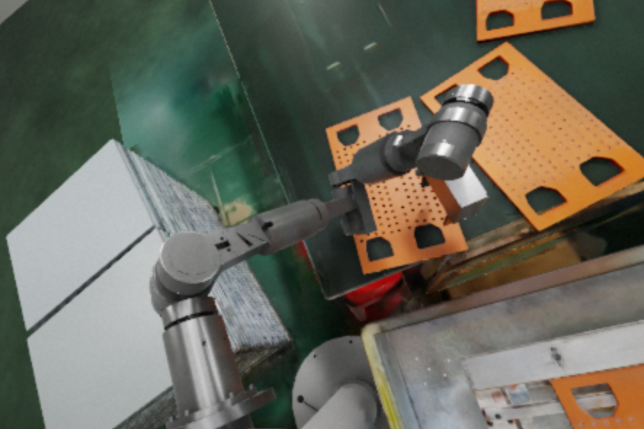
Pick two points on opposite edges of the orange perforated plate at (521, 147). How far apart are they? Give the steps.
Real size ≈ 44.4 cm
Opposite edges: (474, 62), (597, 201)
Apparent size = √((597 - 474)² + (201 - 62)²) = 186 px
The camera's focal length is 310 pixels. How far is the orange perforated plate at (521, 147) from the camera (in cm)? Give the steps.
Distance from the camera = focal length · real size / apparent size = 310 · 44.4 / 186 = 74.0 cm
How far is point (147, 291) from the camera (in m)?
0.976
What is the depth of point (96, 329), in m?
1.011
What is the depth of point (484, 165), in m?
0.731
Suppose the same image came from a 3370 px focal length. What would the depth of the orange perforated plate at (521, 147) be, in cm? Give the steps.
Distance from the camera = focal length · real size / apparent size = 3370 · 44.4 / 186 = 804.5 cm
